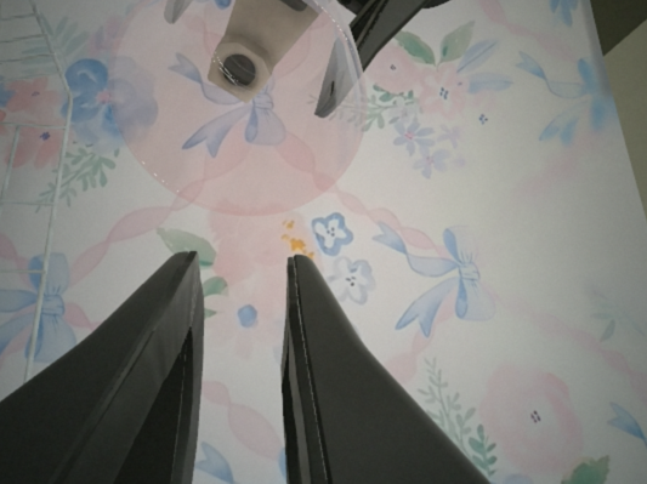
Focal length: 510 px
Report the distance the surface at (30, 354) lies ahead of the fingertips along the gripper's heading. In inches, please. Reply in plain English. The approach depth from the fingertips to the surface at (30, 354) is about 8.9 inches.
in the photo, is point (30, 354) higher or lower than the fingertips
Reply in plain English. In the photo, point (30, 354) appears lower than the fingertips.
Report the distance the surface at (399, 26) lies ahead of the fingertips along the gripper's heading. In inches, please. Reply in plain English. The approach depth from the fingertips to the surface at (399, 26) is about 6.1 inches.
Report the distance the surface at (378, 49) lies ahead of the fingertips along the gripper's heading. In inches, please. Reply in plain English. The approach depth from the fingertips to the surface at (378, 49) is about 5.8 inches.
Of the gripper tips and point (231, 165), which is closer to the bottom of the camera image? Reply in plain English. The gripper tips are closer to the bottom edge than point (231, 165).
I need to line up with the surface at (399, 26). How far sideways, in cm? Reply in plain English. Relative to the jaws, the side-to-side position of the surface at (399, 26) is 5.8 centimeters right.
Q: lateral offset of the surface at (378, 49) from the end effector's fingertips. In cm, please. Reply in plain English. For the fingers to line up with the surface at (378, 49), the hand should shift 4.8 centimeters right.
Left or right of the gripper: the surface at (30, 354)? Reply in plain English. For alignment with the surface at (30, 354), the direction of travel is left.
